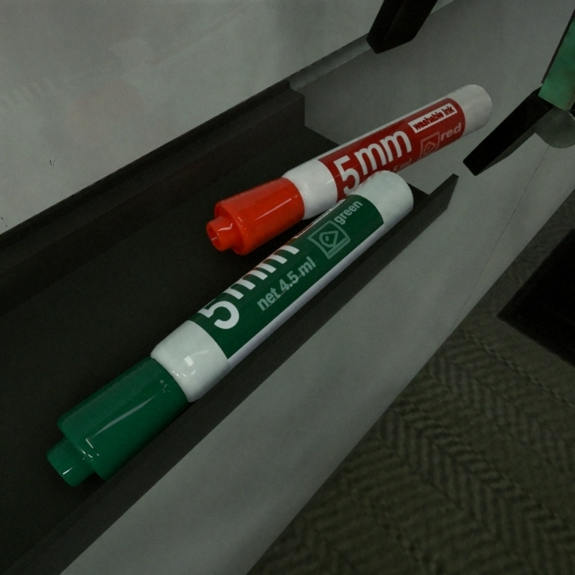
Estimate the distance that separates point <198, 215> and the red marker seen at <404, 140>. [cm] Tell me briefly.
Best guess: 7.7 centimetres.
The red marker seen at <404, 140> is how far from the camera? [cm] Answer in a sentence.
It's roughly 16.6 centimetres from the lens.
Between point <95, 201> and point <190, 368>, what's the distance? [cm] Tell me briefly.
Just about 7.1 centimetres.
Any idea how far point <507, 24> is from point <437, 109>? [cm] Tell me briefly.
Roughly 21.7 centimetres in a straight line.
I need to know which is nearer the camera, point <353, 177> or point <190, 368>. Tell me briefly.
Looks like point <190, 368>.
